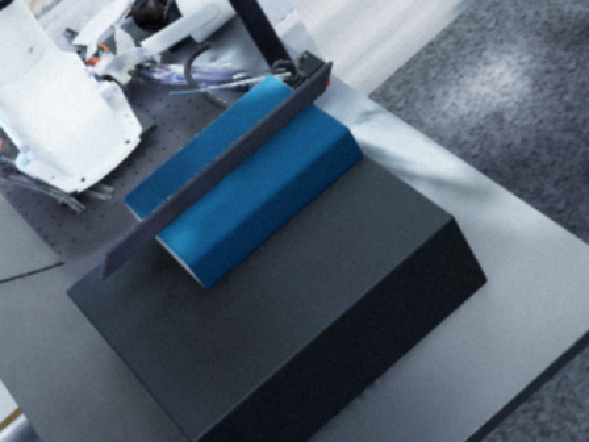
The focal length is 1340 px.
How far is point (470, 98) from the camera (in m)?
2.802
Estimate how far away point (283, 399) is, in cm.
136.5
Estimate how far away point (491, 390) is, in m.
1.353
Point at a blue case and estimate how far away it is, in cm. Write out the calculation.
Location: (264, 183)
Edges: (181, 264), (344, 125)
Size in pixels = √((344 - 181)² + (264 - 125)²) = 214 px
Real size ≈ 23.3 cm
Distance from the camera = focal length × real size / size in pixels = 1340 × 23.3 / 214 = 145.9 cm
